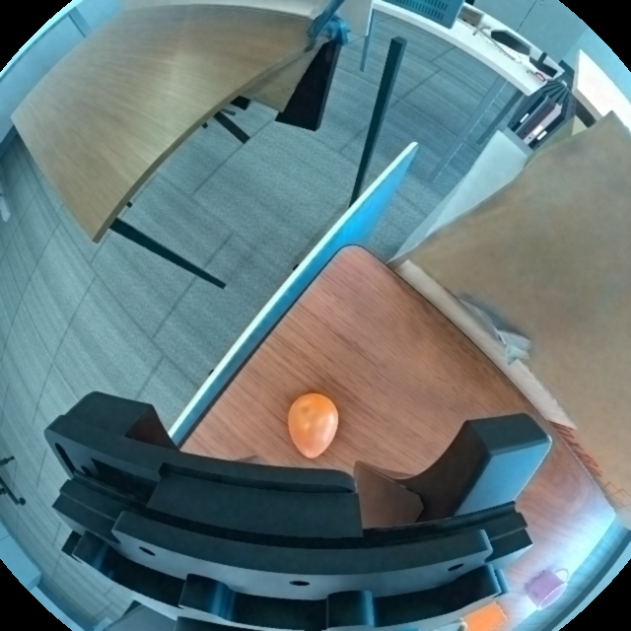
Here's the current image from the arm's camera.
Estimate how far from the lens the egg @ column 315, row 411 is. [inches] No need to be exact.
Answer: 6in.
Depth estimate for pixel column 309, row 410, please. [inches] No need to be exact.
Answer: That's 6in.
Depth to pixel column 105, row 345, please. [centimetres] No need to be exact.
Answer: Approximately 88cm.
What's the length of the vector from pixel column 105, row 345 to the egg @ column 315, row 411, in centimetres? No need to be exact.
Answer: It comes to 111cm.
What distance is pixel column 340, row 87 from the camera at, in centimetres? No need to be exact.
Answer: 97cm from the camera.
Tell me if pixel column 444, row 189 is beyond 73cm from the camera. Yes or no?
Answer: Yes
